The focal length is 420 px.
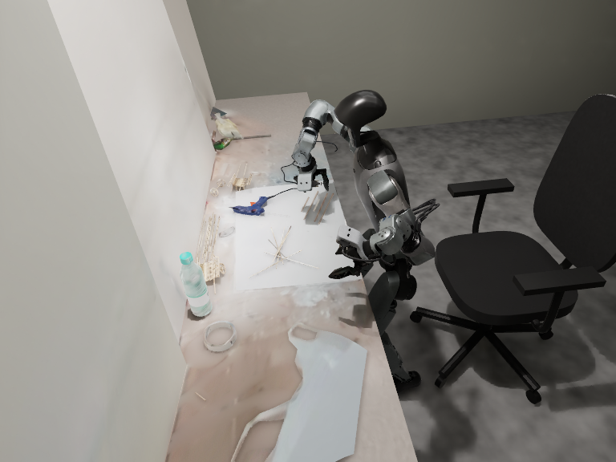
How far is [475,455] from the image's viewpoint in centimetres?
158.9

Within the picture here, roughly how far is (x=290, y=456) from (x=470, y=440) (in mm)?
1064

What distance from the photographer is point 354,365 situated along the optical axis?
1039 millimetres

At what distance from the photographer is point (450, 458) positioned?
1585 millimetres

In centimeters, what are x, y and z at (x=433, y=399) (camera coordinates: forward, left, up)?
(177.7, -52.6, -70.7)

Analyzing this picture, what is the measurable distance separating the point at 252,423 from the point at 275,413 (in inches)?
2.17

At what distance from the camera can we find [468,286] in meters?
1.626

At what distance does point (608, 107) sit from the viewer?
1.424 meters

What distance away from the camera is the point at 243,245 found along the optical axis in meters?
1.468

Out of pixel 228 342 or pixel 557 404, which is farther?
pixel 557 404

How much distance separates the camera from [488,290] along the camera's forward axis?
1.603 metres

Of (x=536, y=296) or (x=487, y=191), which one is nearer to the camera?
(x=536, y=296)

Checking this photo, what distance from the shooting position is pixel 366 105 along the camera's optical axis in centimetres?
111.2

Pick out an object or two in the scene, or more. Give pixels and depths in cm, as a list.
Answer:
- blue hot glue gun [253,211]: 159.9 cm
- tape roll [220,348]: 110.9 cm
- small wooden cart model [206,269]: 133.5 cm
- clear water bottle [200,289]: 115.7 cm
- pale irregular sheet [320,424]: 91.8 cm

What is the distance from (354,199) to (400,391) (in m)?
1.544

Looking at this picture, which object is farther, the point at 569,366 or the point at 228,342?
the point at 569,366

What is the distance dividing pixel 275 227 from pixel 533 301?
0.980 meters

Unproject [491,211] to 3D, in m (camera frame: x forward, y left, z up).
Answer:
(2.834, -1.225, 0.131)
